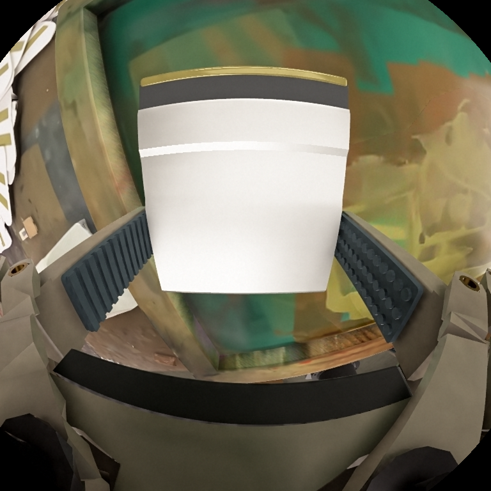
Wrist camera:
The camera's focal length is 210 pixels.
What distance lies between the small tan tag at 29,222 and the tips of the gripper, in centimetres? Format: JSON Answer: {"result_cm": 25.6}
